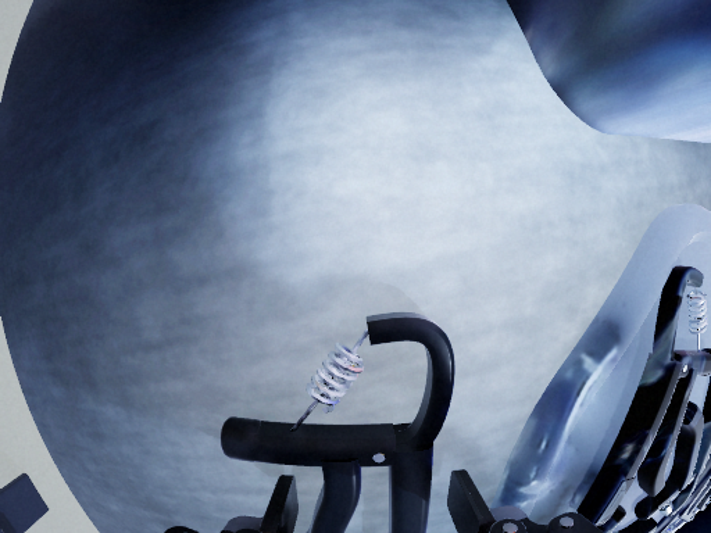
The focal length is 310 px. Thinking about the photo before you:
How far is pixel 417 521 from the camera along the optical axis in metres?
0.097

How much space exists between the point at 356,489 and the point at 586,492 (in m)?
0.144

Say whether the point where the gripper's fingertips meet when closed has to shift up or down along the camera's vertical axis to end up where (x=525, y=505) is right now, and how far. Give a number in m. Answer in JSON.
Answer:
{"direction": "down", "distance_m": 0.022}

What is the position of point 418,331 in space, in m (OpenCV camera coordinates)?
(0.020, 0.020, 0.096)

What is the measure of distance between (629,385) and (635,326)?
0.038m

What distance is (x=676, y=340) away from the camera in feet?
0.350

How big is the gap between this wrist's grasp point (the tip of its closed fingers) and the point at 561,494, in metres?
0.110

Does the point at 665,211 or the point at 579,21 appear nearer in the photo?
the point at 579,21

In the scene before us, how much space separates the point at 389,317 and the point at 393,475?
0.061 m

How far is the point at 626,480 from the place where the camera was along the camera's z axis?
0.092 metres

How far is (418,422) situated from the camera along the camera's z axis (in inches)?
4.05

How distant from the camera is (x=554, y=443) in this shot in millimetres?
103

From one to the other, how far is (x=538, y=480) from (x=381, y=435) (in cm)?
8.6

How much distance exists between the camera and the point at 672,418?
9.3cm

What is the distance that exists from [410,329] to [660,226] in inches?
5.35

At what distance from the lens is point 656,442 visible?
0.331ft

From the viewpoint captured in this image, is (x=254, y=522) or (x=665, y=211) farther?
(x=665, y=211)

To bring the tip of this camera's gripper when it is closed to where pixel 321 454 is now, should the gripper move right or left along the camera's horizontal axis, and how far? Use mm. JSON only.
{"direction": "left", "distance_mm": 20}

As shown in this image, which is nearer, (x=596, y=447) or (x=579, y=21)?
(x=579, y=21)

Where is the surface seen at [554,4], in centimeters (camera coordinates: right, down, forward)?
(7.5, -9.9, 7.1)

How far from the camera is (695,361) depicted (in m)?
0.091

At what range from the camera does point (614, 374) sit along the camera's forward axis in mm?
109

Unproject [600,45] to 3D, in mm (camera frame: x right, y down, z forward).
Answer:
(83, -75, 63)

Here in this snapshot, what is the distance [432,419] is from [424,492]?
0.107 feet

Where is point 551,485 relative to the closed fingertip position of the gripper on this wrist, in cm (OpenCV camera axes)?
(9.5, 2.0, 0.0)
